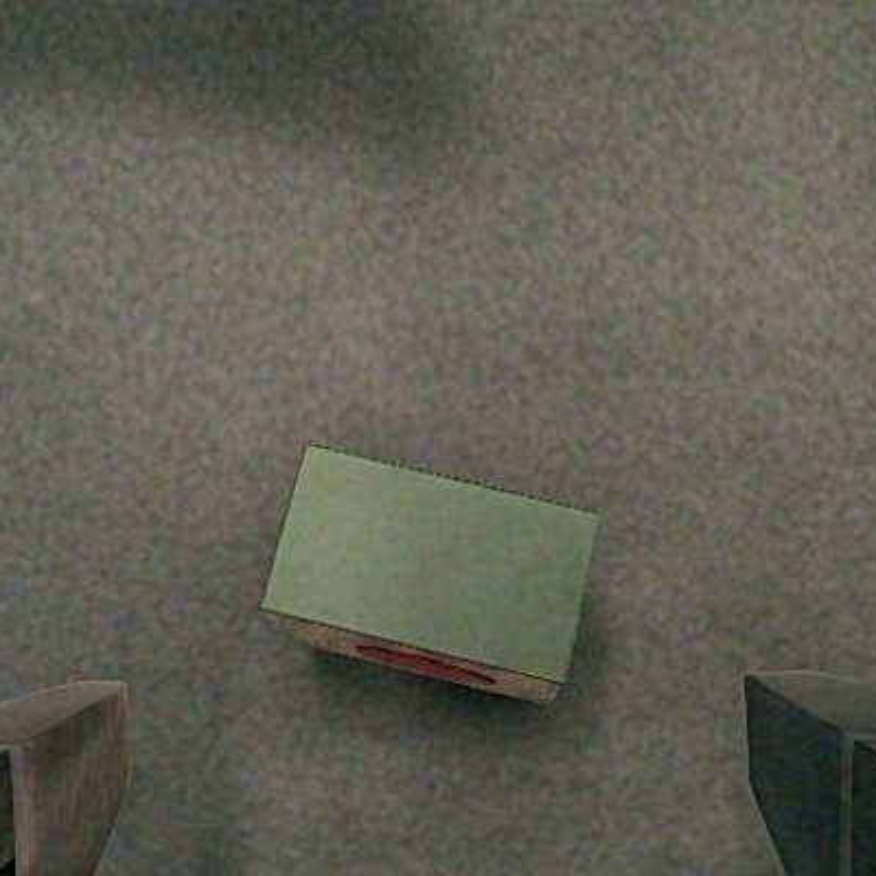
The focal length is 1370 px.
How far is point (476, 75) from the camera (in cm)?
21.5
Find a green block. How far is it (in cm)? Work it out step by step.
Location: (362, 590)
Endpoints: (278, 535), (582, 611)
Apparent span = √((582 - 278)² + (611 - 535)²) = 313 px
True span ≈ 3.6 cm
Distance from the camera = focal length · true span / apparent span = 1370 · 3.6 / 313 = 15.8 cm
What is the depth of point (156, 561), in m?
0.196
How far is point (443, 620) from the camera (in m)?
0.156
